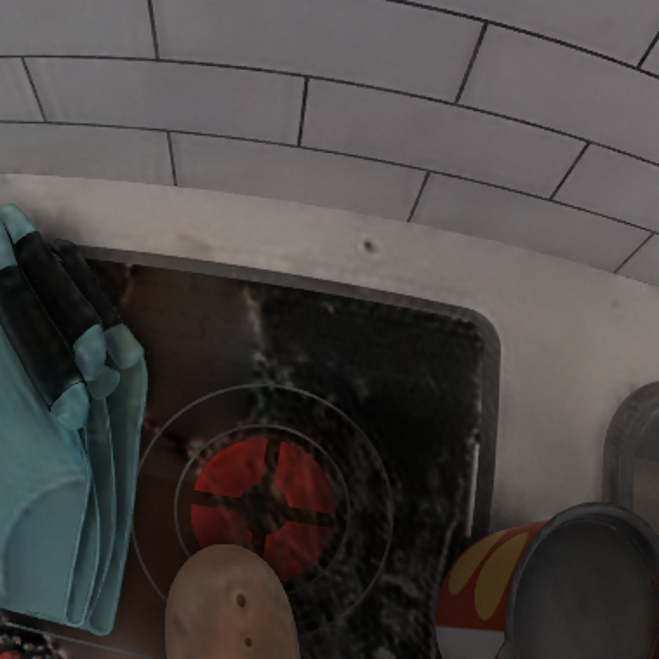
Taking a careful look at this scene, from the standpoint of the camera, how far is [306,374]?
0.238 meters

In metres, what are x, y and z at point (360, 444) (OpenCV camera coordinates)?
(0.011, 0.040, 0.230)

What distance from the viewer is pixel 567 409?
0.252 m

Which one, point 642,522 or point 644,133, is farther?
point 644,133

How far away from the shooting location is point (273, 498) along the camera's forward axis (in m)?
0.218

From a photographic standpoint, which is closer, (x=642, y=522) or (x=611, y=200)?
(x=642, y=522)

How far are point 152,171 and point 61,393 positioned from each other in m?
0.115

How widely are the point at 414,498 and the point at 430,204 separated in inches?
4.59

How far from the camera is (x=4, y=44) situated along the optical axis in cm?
19.4

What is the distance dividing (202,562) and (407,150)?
0.160 meters

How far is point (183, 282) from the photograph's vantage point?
0.810ft

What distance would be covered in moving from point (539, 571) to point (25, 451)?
0.540 ft

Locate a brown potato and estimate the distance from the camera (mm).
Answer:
(219, 611), 170 mm

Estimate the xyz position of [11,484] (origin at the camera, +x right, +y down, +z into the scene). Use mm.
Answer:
(-104, 49, 191)

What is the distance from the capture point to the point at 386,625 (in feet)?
0.673

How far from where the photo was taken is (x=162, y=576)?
0.201m

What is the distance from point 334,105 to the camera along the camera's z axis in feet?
0.718

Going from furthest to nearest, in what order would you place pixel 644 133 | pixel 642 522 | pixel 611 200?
pixel 611 200 > pixel 644 133 > pixel 642 522
